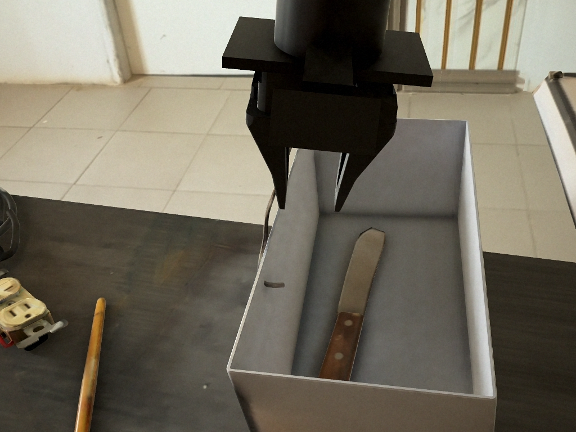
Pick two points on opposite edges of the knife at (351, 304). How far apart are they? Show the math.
True span ≈ 2.3 cm
Opposite edges: (339, 301), (366, 308)
Apparent span = √((366 − 339)² + (308 − 301)²) = 28 px
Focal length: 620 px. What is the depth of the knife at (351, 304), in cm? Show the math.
Depth = focal length × true span / apparent span = 620 × 2.3 / 28 = 50.9 cm
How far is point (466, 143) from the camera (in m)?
0.525
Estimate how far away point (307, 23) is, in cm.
29.4
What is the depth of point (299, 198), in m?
0.500
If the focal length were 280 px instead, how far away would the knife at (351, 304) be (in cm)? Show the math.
Depth = focal length × true span / apparent span = 280 × 2.3 / 28 = 23.0 cm
